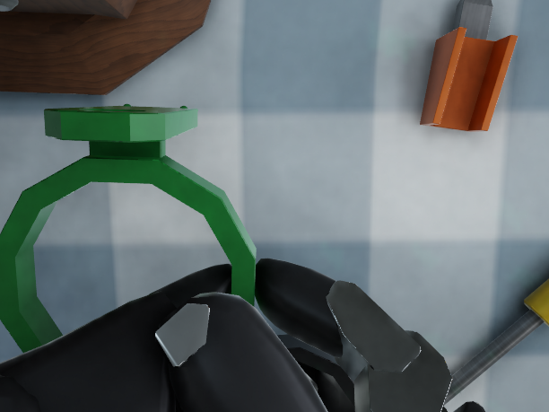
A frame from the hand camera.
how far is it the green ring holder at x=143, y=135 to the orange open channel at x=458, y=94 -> ~0.141 m
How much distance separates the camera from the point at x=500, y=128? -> ~0.202 m
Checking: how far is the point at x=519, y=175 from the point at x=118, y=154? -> ~0.167 m
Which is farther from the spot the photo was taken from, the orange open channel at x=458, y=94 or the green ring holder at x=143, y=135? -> the orange open channel
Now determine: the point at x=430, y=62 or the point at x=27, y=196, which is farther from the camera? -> the point at x=430, y=62
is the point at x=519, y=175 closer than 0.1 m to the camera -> no
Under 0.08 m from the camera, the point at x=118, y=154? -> no
